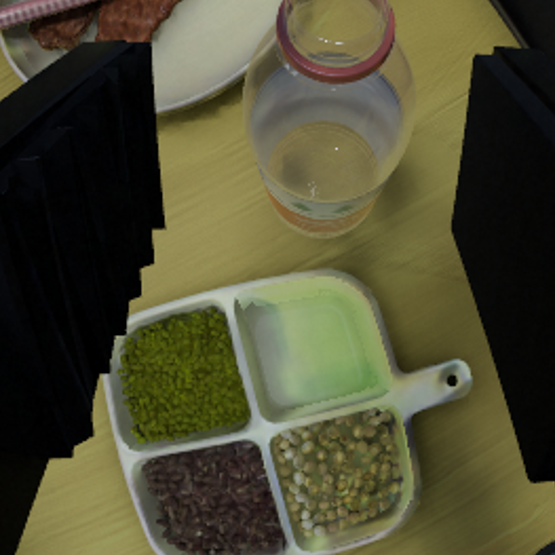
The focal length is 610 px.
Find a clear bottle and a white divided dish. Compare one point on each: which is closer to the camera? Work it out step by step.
Clear bottle: pixel (340, 161), depth ≈ 18.9 cm
White divided dish: pixel (290, 338), depth ≈ 35.0 cm
Compare the depths: 18.9 < 35.0
Closer: clear bottle
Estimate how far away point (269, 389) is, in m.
0.346
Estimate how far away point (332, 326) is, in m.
0.351
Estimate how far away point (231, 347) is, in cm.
34.4
